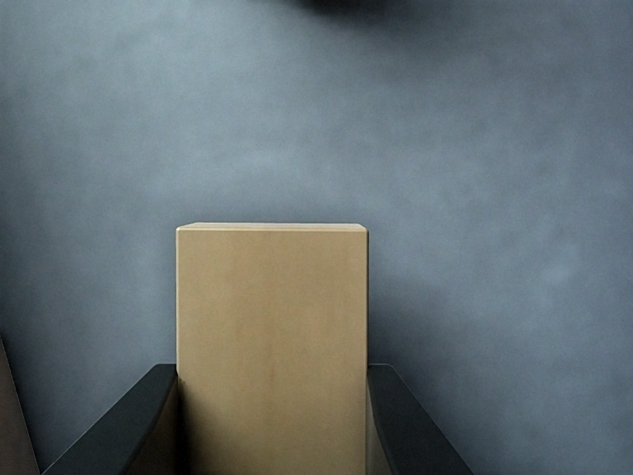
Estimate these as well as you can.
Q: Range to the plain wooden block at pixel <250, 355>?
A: The camera is 0.086 m from the plain wooden block at pixel <250, 355>.
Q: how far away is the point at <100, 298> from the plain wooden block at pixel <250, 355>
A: Around 0.046 m, point to point.
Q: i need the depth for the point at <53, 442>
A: Roughly 0.118 m from the viewpoint.
